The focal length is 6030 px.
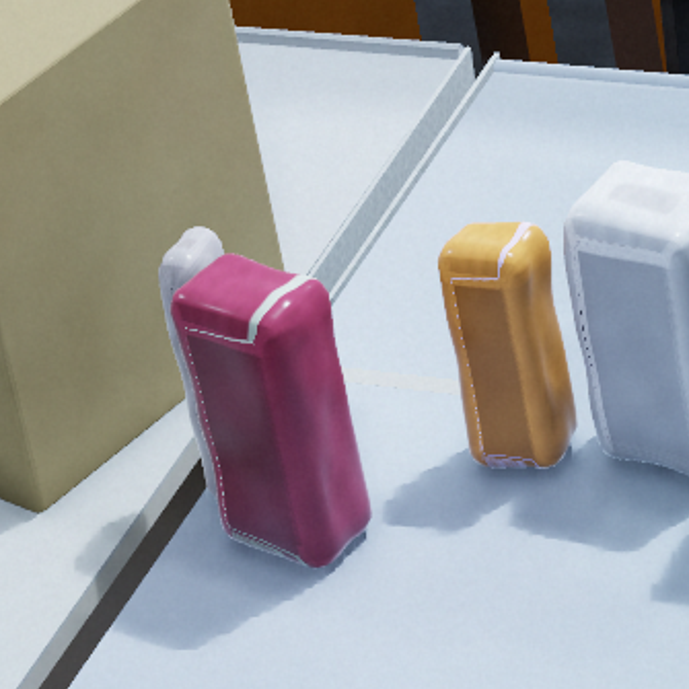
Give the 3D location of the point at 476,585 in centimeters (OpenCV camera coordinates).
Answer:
(6.4, 11.7, 292.6)

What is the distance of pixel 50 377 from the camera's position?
3.01 metres

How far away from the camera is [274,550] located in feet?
9.71

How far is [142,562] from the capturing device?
3219 millimetres

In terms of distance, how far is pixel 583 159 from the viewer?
3217mm

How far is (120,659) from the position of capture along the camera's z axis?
2926mm

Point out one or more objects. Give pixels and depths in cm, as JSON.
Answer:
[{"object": "small carton", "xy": [11, 274], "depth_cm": 296.3}, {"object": "box", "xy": [301, 469], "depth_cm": 291.5}]

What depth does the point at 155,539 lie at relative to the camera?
3.21 metres

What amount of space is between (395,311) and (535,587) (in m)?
0.26

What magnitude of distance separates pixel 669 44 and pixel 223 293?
82.6 cm

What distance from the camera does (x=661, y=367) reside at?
9.590 ft

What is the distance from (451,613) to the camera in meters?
2.91

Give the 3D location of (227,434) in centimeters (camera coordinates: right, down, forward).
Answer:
(-5.7, 4.4, 293.2)

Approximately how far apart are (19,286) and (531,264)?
0.26 m
